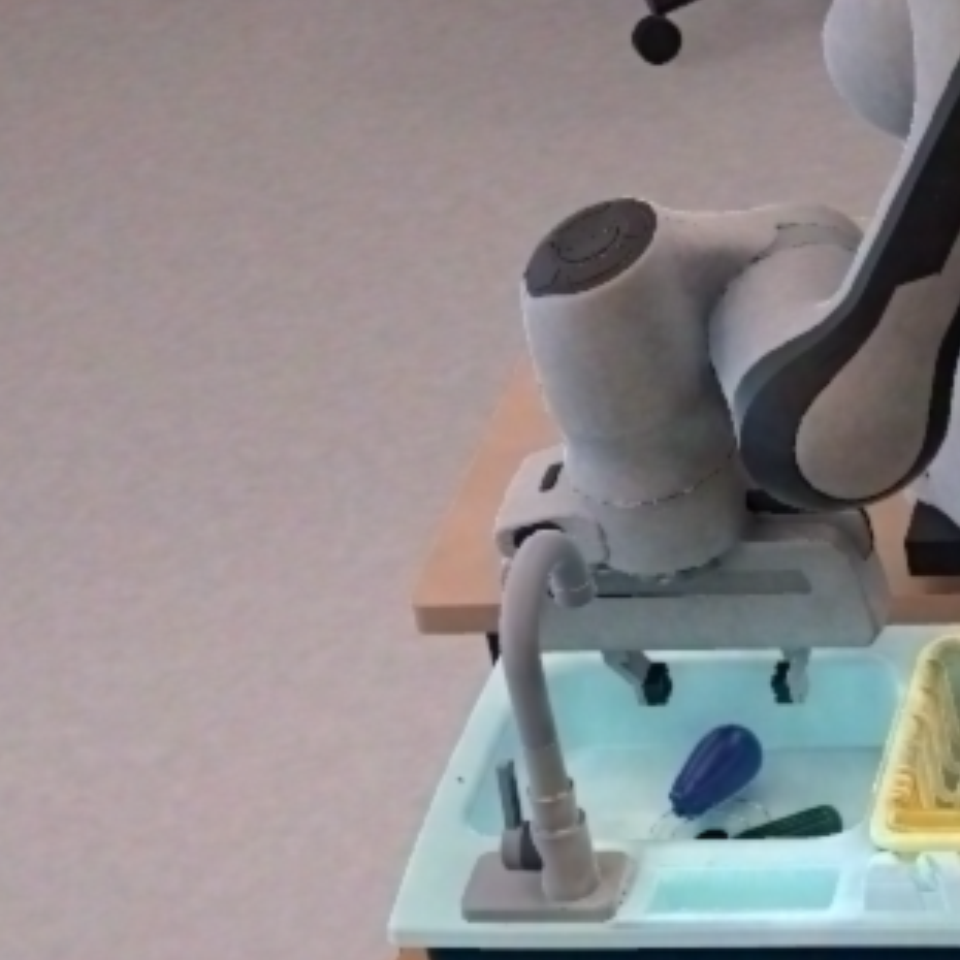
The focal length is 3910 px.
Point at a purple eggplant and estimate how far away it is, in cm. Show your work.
Pixel: (707, 766)
Edge pixels: (672, 813), (752, 734)
Size in pixels = √((752 - 672)² + (813 - 734)²) = 112 px
Actual size ≈ 6.0 cm
Depth = focal length × actual size / size in pixels = 3910 × 6.0 / 112 = 209.5 cm
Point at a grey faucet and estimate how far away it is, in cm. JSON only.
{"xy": [524, 893], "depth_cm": 193.9}
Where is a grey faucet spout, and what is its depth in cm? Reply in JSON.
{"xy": [543, 853], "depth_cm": 191.4}
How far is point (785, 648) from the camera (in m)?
2.011
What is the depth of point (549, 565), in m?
1.867
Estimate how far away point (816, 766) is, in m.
2.099
